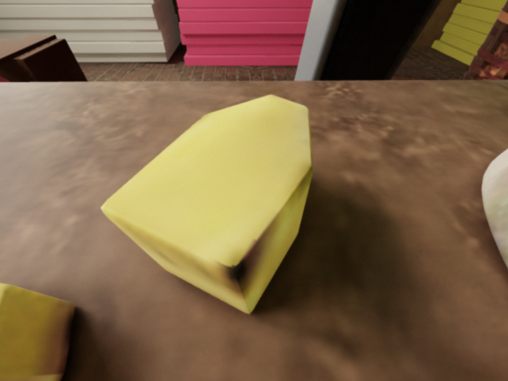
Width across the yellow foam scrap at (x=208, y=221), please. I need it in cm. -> 5.9cm
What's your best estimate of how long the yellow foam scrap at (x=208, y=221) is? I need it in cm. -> 9.0cm
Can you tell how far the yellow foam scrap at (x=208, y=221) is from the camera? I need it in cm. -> 5.3cm
